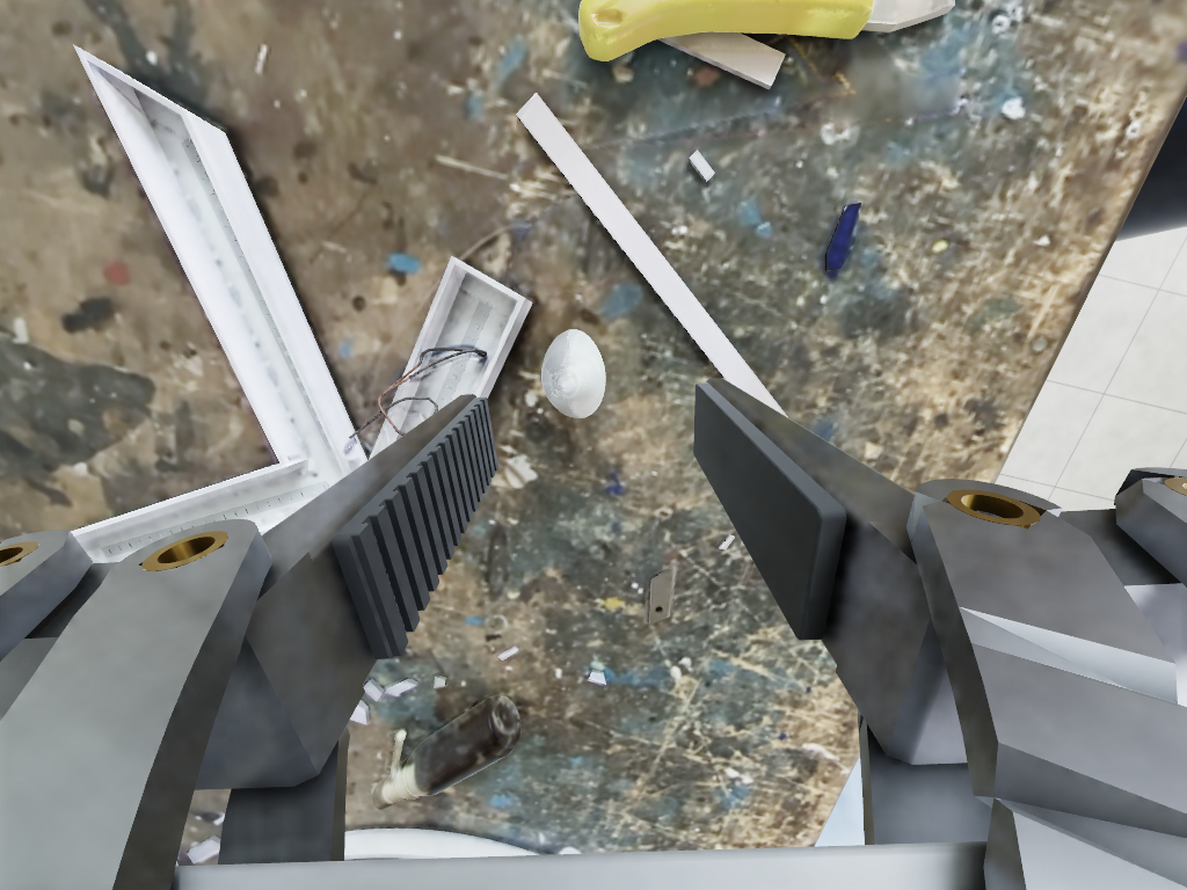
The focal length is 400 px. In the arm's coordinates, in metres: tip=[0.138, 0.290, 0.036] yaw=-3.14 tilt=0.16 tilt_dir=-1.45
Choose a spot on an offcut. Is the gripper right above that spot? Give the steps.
Offcut: pixel (720, 48)
Spot straight below the gripper: (598, 393)
Offset right in the image ≈ 0.070 m
Offset up in the image ≈ 0.161 m
Image right, in the arm's axes = (cos(yaw), sin(yaw)) = (cos(-3.14), sin(-3.14)) = (-1.000, -0.002)
Image up, in the arm's axes = (-sin(yaw), cos(yaw)) = (0.002, -1.000)
Move = offset right × image right + offset up × image up = 0.070 × (-1.000, -0.002) + 0.161 × (0.002, -1.000) = (-0.070, -0.161) m
New position = tip + move = (0.138, 0.290) + (-0.070, -0.161) = (0.068, 0.129) m
Length of the move = √((-0.070)² + (-0.161)²) = 0.176 m
Lined up (within 0.02 m)? 0.176 ≥ 0.02, so no
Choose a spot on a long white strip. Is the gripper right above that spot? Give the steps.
Long white strip: pixel (537, 111)
Spot straight below the gripper: (598, 393)
Offset right in the image ≈ -0.024 m
Offset up in the image ≈ 0.142 m
Image right, in the arm's axes = (cos(yaw), sin(yaw)) = (cos(-3.14), sin(-3.14)) = (-1.000, -0.002)
Image up, in the arm's axes = (-sin(yaw), cos(yaw)) = (0.002, -1.000)
Move = offset right × image right + offset up × image up = -0.024 × (-1.000, -0.002) + 0.142 × (0.002, -1.000) = (0.024, -0.142) m
New position = tip + move = (0.138, 0.290) + (0.024, -0.142) = (0.162, 0.148) m
Length of the move = √(0.024² + (-0.142)²) = 0.144 m
Lined up (within 0.02 m)? 0.144 ≥ 0.02, so no
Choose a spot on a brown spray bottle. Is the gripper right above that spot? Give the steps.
Brown spray bottle: pixel (430, 763)
Spot straight below the gripper: (598, 393)
Offset right in the image ≈ -0.132 m
Offset up in the image ≈ -0.249 m
Image right, in the arm's axes = (cos(yaw), sin(yaw)) = (cos(-3.14), sin(-3.14)) = (-1.000, -0.002)
Image up, in the arm's axes = (-sin(yaw), cos(yaw)) = (0.002, -1.000)
Move = offset right × image right + offset up × image up = -0.132 × (-1.000, -0.002) + (-0.249) × (0.002, -1.000) = (0.132, 0.249) m
New position = tip + move = (0.138, 0.290) + (0.132, 0.249) = (0.270, 0.539) m
Length of the move = √(0.132² + 0.249²) = 0.282 m
Lined up (within 0.02 m)? 0.282 ≥ 0.02, so no
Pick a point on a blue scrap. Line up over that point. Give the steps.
Blue scrap: pixel (844, 242)
Spot straight below the gripper: (598, 393)
Offset right in the image ≈ 0.138 m
Offset up in the image ≈ 0.067 m
Image right, in the arm's axes = (cos(yaw), sin(yaw)) = (cos(-3.14), sin(-3.14)) = (-1.000, -0.002)
Image up, in the arm's axes = (-sin(yaw), cos(yaw)) = (0.002, -1.000)
Move = offset right × image right + offset up × image up = 0.138 × (-1.000, -0.002) + 0.067 × (0.002, -1.000) = (-0.138, -0.067) m
New position = tip + move = (0.138, 0.290) + (-0.138, -0.067) = (0.000, 0.223) m
Length of the move = √((-0.138)² + (-0.067)²) = 0.153 m
Already lined up (within 0.02 m)? 0.153 ≥ 0.02, so no
